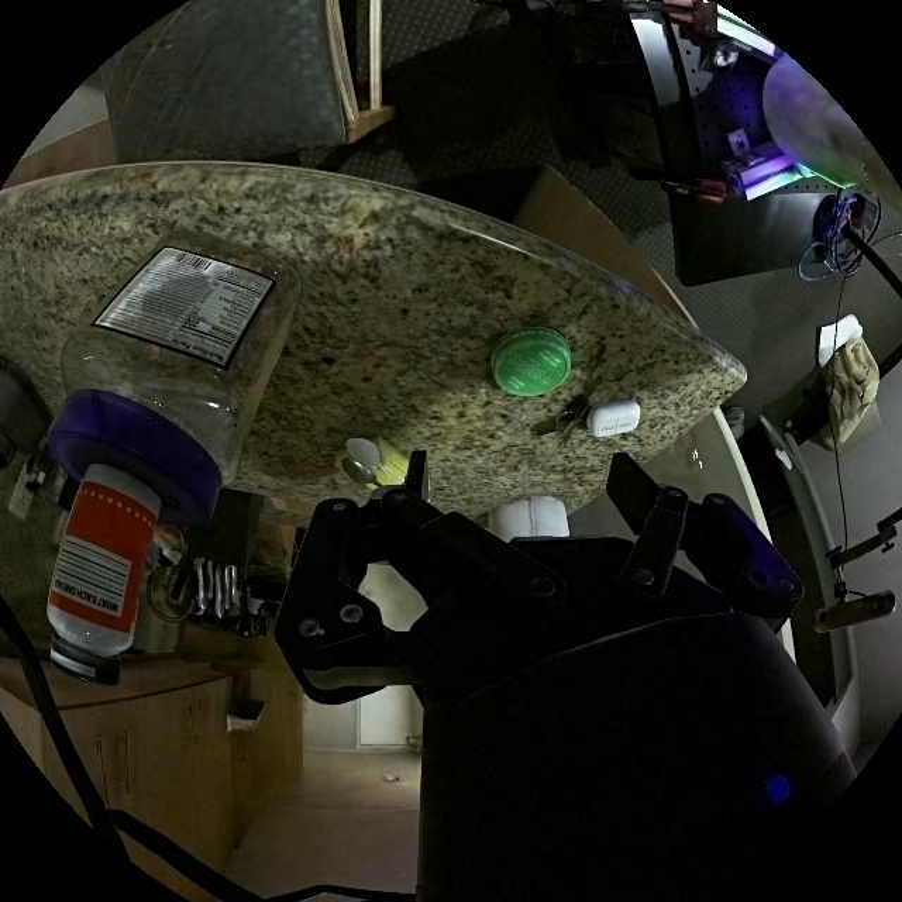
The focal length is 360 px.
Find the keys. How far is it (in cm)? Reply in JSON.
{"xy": [579, 402], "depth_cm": 34.6}
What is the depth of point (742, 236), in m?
0.353
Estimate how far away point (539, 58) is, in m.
0.539
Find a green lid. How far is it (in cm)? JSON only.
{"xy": [539, 357], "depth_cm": 28.7}
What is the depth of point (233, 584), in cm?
60.5
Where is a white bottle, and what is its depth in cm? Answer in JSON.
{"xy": [126, 515], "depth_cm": 11.9}
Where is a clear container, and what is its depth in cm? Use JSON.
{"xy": [150, 344], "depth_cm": 13.0}
